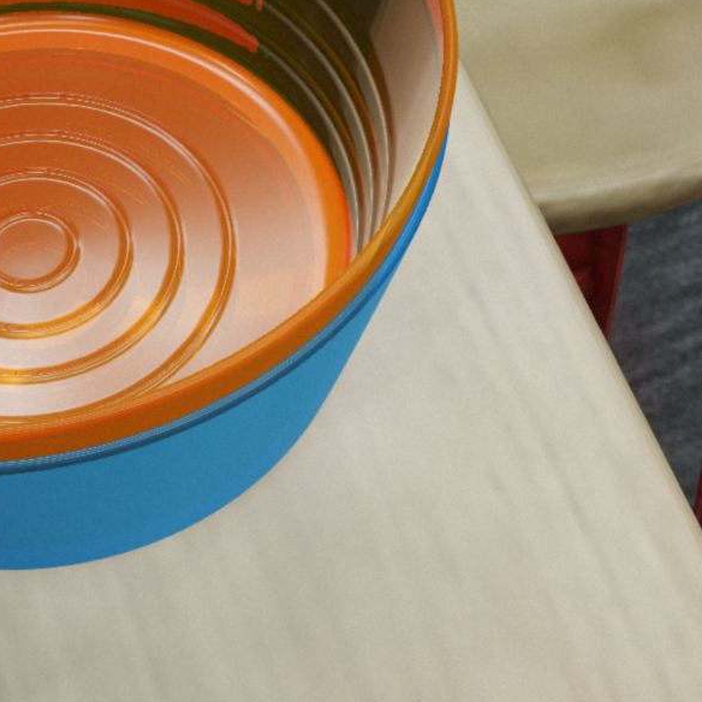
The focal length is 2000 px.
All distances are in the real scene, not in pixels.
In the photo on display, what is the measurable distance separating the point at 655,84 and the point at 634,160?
3.7 centimetres

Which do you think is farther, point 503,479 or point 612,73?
point 612,73

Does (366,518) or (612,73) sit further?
(612,73)

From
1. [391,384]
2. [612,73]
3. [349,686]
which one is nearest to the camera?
[349,686]

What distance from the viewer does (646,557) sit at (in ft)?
0.911

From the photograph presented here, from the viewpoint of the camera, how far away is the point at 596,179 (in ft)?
2.316

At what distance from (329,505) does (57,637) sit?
0.042m

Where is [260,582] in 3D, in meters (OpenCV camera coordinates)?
(-0.012, 0.032, 0.274)

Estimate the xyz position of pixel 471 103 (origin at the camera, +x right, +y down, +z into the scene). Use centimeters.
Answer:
(1.9, -4.0, 32.3)

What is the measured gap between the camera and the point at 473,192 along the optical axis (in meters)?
0.313

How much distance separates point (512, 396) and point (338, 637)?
0.153 feet

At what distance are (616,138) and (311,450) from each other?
45.0 centimetres

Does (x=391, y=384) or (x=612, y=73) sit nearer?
(x=391, y=384)

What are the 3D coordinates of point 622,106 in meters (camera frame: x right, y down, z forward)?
(0.097, -0.088, 0.724)

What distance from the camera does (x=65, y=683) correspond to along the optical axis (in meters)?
0.265

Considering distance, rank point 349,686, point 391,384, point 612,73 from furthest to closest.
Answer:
point 612,73 → point 391,384 → point 349,686

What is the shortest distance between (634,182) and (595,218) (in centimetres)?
1.9

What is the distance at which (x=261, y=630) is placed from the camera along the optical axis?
270 mm

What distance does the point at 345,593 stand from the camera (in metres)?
0.274

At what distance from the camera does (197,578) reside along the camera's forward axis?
275 mm

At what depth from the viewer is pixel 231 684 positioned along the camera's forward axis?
0.266m

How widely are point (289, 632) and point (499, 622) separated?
2.9 cm

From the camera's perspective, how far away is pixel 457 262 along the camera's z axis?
305 mm
